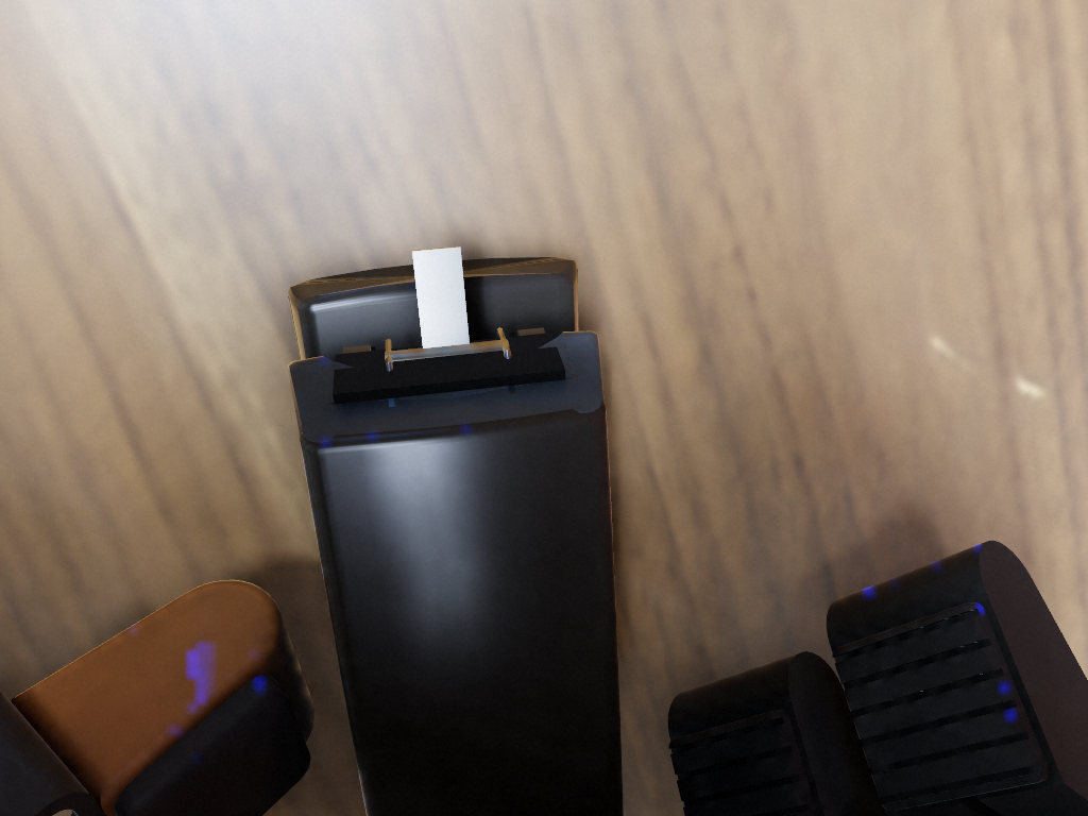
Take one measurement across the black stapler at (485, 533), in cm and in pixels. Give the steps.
Physical size ≈ 3.1 cm
Edges: (317, 543), (611, 526)
Apparent size = √((611 − 317)² + (543 − 526)²) = 294 px
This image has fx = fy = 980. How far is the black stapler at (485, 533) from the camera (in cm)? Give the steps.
Distance = focal length × physical size ÷ apparent size = 980 × 3.1 ÷ 294 = 10.3 cm
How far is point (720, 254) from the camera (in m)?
0.14
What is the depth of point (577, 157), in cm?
13.0
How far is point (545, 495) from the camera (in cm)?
10.3
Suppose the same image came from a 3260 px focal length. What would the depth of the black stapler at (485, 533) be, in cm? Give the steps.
Distance = focal length × physical size ÷ apparent size = 3260 × 3.1 ÷ 294 = 34.4 cm
